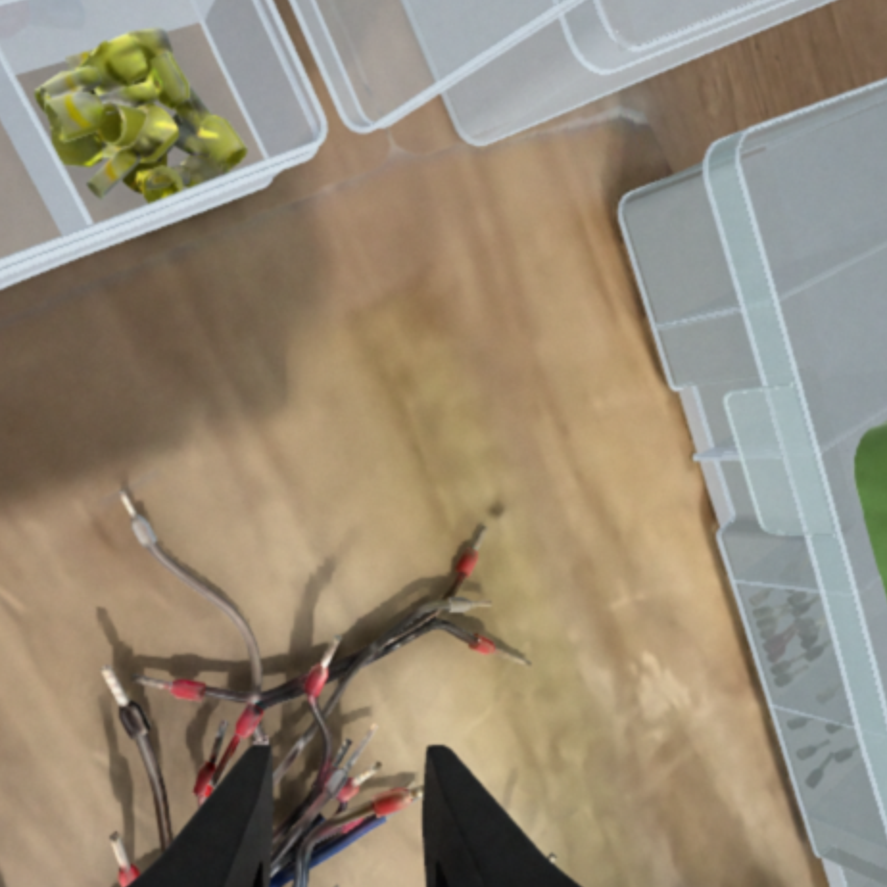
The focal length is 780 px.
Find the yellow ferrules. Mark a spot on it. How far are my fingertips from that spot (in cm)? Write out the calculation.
Where the fingertips would meet: pixel (348, 780), depth ≈ 11.1 cm
Yellow ferrules: pixel (79, 93), depth ≈ 14.2 cm
Forward = object depth - fingertip depth = 14.2 - 11.1 = 3.1 cm
Right of the fingertips ≈ -5.0 cm
Down from the fingertips ≈ -11.4 cm
Straight-line distance = √(forward² + right² + down²) = √(3.1² + (-5.0)² + (-11.4)²) = 12.8 cm
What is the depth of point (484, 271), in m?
0.20
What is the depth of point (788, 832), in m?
0.26
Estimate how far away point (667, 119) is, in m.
0.23
